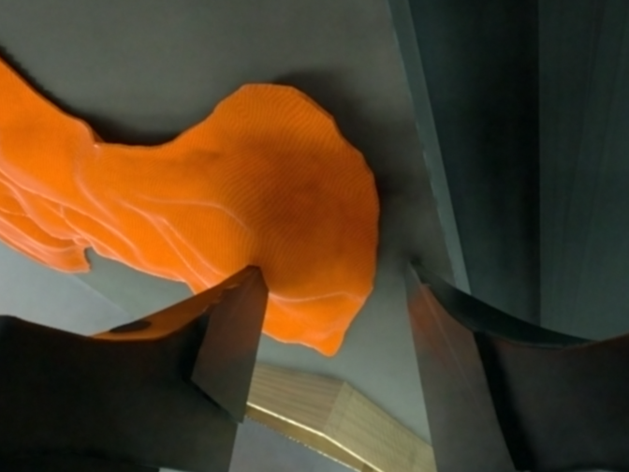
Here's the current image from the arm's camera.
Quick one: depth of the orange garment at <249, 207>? 4.1 inches
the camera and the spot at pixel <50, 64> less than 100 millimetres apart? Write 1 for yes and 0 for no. 0
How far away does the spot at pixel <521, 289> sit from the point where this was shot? 5.5 inches
